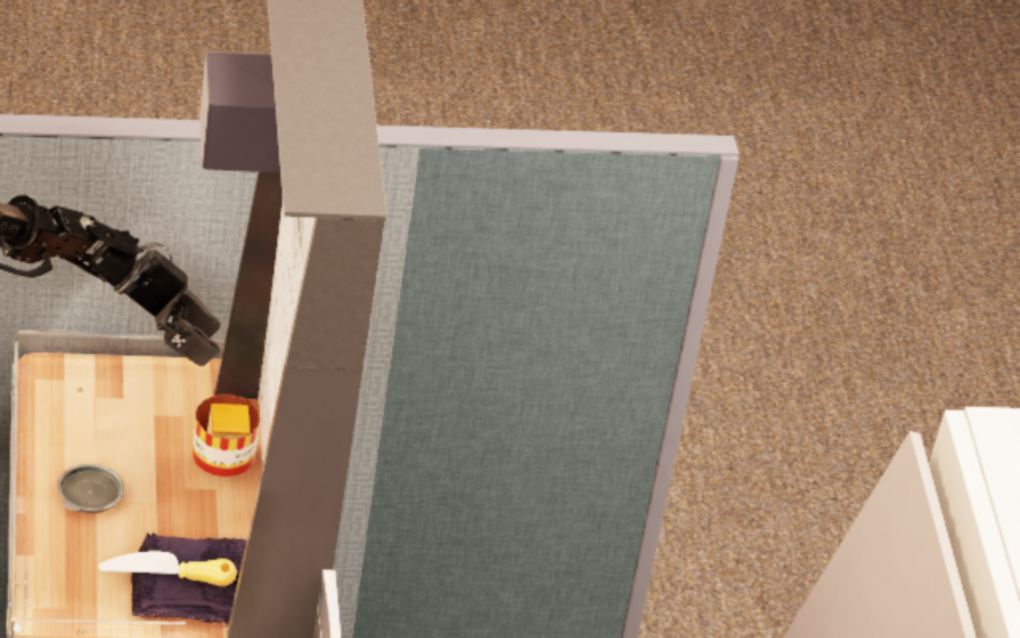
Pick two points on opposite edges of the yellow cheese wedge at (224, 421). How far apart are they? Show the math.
Actual size: about 3.8 cm
Endpoints: (209, 421), (248, 421)
Apparent size = 248 - 209 = 39 px
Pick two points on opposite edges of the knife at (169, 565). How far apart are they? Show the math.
Actual size: about 11.9 cm
Endpoints: (111, 558), (235, 574)
Apparent size = sqrt((235 - 111)^2 + (574 - 558)^2) = 125 px
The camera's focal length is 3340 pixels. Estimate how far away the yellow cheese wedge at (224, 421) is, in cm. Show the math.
Distance from the camera = focal length * actual size / apparent size = 3340 * 3.8 / 39 = 325.4 cm
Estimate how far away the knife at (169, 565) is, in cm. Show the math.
Distance from the camera = focal length * actual size / apparent size = 3340 * 11.9 / 125 = 318.0 cm
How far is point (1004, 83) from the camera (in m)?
4.901
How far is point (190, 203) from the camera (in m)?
3.356
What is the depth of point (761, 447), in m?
4.238
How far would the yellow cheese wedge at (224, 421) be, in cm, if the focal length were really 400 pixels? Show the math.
Distance from the camera = focal length * actual size / apparent size = 400 * 3.8 / 39 = 39.0 cm
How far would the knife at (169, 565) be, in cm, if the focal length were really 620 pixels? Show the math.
Distance from the camera = focal length * actual size / apparent size = 620 * 11.9 / 125 = 59.0 cm
